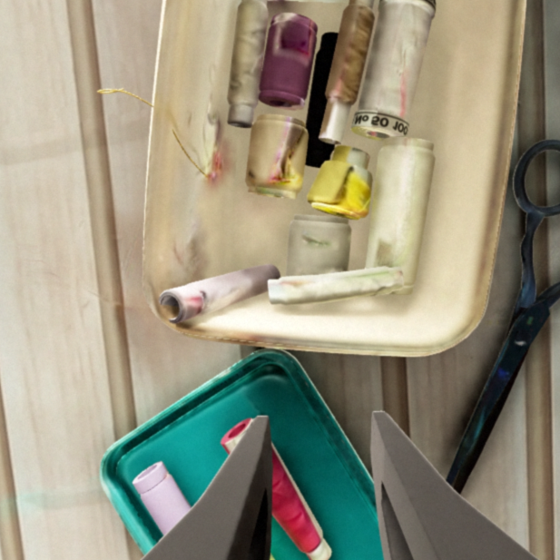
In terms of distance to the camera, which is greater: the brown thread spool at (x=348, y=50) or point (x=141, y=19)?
point (x=141, y=19)
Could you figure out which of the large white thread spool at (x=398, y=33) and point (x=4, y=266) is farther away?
point (x=4, y=266)
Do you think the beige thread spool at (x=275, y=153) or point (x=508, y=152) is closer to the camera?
point (x=508, y=152)
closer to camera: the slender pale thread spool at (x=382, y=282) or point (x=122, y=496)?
slender pale thread spool at (x=382, y=282)
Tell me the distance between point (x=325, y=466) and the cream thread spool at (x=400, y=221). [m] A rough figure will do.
0.10
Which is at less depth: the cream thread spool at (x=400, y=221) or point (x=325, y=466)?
cream thread spool at (x=400, y=221)
